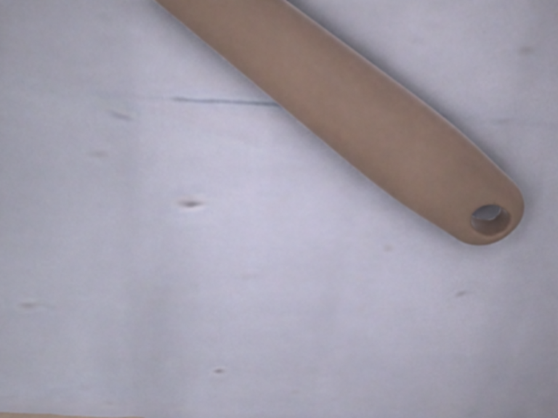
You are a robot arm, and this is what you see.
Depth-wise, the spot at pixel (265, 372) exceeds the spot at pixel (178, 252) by 3.1 cm.
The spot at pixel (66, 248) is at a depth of 20.1 cm.
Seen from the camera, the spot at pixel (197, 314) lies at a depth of 21.7 cm.
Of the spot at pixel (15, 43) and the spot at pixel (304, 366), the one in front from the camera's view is the spot at pixel (15, 43).
